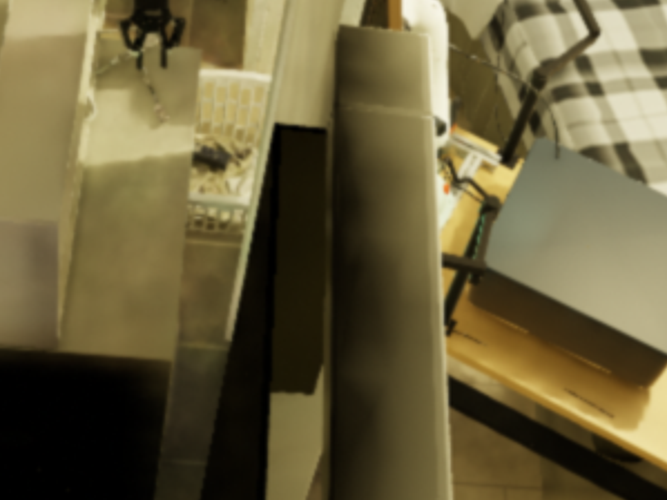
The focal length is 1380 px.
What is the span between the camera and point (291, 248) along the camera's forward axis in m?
2.016

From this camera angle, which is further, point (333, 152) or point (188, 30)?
point (188, 30)

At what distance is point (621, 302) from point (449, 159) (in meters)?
0.562

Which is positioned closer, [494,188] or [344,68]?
[344,68]

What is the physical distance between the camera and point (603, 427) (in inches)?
121.36

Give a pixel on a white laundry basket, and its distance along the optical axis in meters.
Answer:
(266, 79), 3.646 meters

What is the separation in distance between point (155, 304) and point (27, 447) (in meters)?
0.462

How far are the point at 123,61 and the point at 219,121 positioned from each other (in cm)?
99.4

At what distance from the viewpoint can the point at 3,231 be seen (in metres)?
2.187

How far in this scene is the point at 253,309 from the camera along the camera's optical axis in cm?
183.3

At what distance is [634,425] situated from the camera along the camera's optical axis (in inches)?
122.01

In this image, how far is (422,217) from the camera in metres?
1.669

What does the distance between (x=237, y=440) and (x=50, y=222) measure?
0.526 metres

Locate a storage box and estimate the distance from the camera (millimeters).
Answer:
(565,293), 3046 millimeters

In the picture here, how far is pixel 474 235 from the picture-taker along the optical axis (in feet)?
9.389

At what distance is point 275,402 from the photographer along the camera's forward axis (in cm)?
240.8

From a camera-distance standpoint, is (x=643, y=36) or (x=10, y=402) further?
(x=643, y=36)

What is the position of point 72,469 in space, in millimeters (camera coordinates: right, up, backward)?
(-532, -447, -2886)

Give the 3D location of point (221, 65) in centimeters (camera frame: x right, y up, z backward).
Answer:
(-32.1, 53.1, -398.3)
